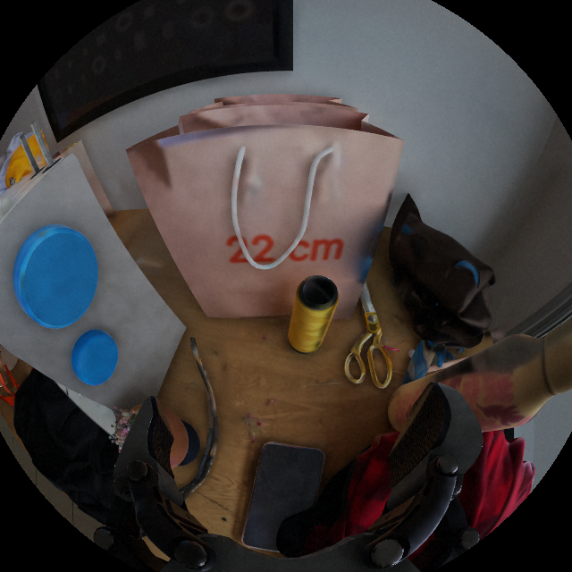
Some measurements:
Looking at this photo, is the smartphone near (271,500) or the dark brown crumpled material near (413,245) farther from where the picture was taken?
The dark brown crumpled material
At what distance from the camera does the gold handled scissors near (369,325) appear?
Approx. 31.6 centimetres
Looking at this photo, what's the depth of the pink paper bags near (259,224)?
Approx. 20.0 centimetres
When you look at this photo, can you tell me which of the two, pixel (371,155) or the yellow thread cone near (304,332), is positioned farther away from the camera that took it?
The yellow thread cone near (304,332)
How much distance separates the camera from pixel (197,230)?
Approx. 19.9 centimetres
